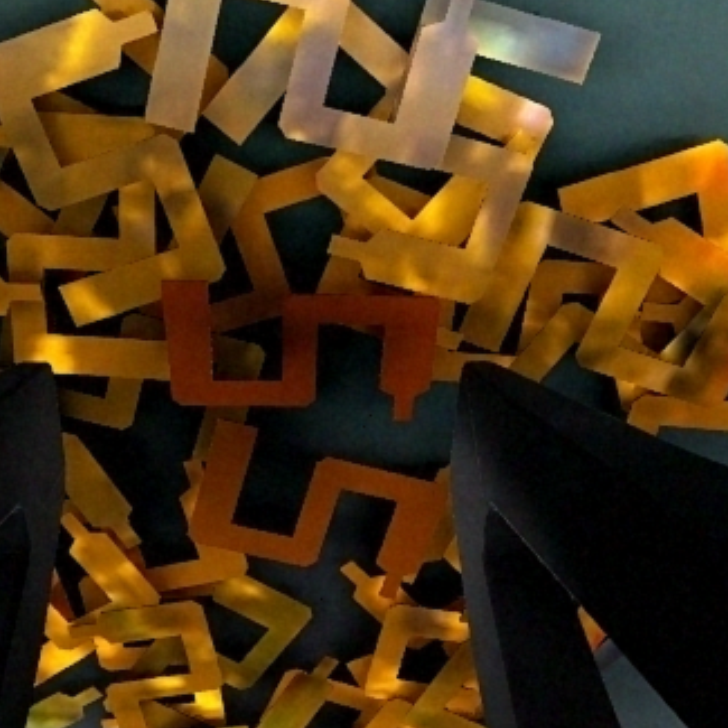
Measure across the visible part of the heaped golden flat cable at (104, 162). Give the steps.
True span ≈ 1.5 cm
Endpoints: (31, 189), (174, 138)
Span in the image = √((174 - 31)² + (189 - 138)²) = 152 px
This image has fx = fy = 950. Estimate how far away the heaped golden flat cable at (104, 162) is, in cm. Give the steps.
Distance = focal length × true span / span in the image = 950 × 1.5 / 152 = 9.4 cm
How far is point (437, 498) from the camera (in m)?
0.110
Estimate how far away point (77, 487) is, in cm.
10.7
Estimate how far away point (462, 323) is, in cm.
10.1
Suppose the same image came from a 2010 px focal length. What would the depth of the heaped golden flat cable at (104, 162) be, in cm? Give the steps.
Distance = focal length × true span / span in the image = 2010 × 1.5 / 152 = 19.8 cm
